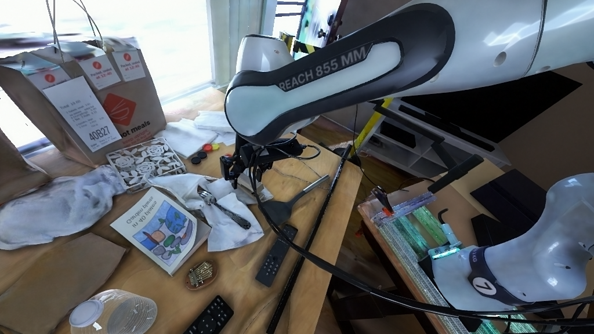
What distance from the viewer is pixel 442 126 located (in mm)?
1657

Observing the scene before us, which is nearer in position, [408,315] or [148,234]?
[148,234]

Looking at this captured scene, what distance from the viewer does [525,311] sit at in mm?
227

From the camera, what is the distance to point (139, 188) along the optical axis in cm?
54.1

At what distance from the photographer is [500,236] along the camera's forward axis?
2.250ft

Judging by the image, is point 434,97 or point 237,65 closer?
point 237,65

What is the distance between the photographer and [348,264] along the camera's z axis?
4.265 ft

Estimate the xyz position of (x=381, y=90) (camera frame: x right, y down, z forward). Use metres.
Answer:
(0.077, -0.070, 0.166)

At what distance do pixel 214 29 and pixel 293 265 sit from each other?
1.068 m

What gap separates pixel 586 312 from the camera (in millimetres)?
632

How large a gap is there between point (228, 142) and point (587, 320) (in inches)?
50.03

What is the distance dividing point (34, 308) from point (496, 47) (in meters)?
0.761

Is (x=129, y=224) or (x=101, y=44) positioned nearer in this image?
(x=129, y=224)

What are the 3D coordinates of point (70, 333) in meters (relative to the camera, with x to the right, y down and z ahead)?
(-0.423, 0.312, 0.341)

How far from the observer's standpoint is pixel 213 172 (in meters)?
0.642

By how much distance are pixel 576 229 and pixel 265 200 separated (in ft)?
2.171

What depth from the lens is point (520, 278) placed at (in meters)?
0.366
